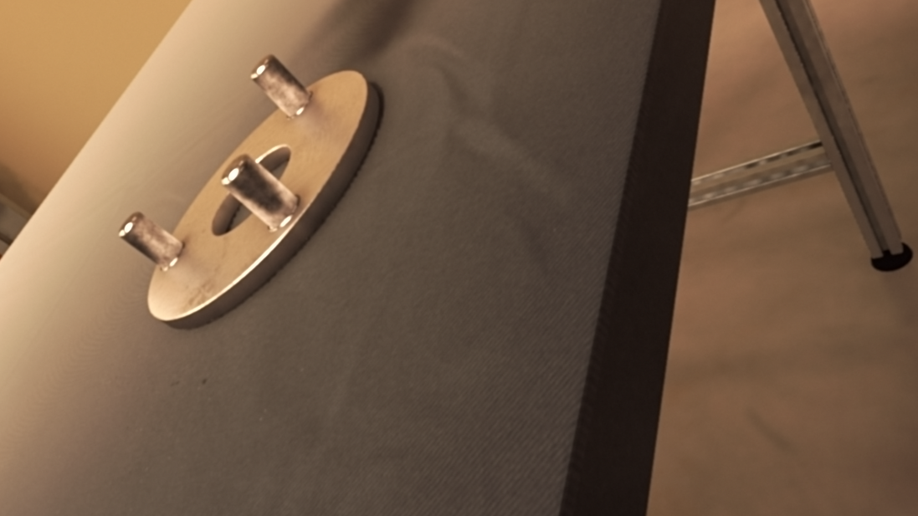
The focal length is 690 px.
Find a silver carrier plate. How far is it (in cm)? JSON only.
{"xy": [199, 268], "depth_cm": 29.0}
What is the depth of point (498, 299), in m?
0.158
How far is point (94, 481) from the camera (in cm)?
25.8
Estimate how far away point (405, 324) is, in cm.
17.8
